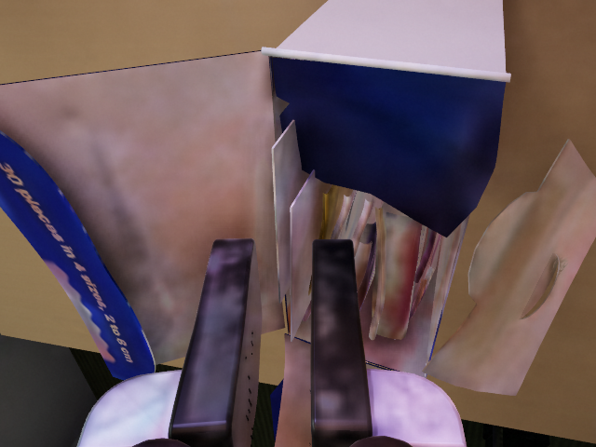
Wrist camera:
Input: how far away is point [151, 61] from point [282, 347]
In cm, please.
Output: Straight line: 16.4 cm.
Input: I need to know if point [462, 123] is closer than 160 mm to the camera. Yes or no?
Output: yes
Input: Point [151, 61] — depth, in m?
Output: Its depth is about 0.211 m.
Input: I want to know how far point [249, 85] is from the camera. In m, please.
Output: That's 0.085 m.
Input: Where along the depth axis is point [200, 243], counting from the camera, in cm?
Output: That's 10.1 cm.
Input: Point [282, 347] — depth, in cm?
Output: I'd estimate 29.4 cm.
